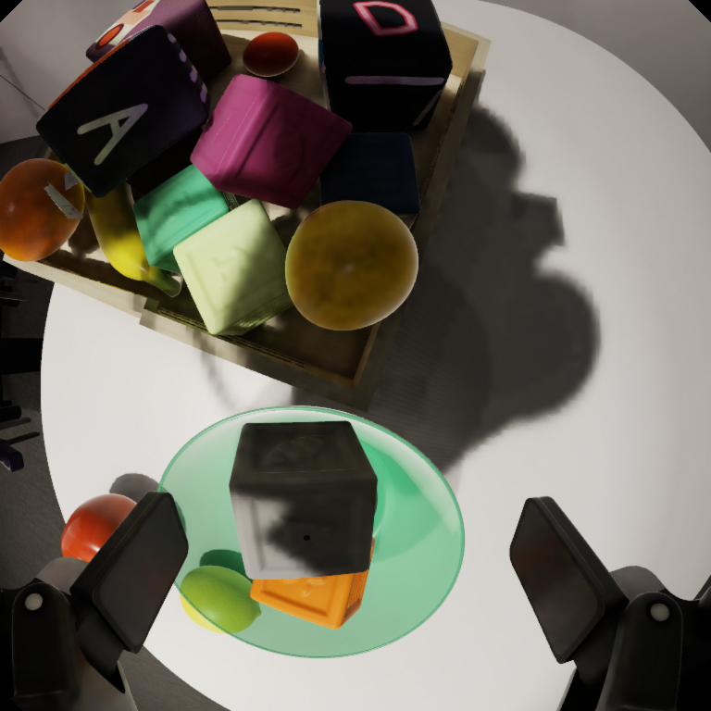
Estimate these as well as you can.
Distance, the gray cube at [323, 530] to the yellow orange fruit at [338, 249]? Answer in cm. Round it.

10

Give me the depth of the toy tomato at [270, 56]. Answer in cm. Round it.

17

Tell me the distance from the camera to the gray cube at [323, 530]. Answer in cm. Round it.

12

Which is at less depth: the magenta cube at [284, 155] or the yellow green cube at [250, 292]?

magenta cube

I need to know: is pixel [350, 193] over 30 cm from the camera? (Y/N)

N

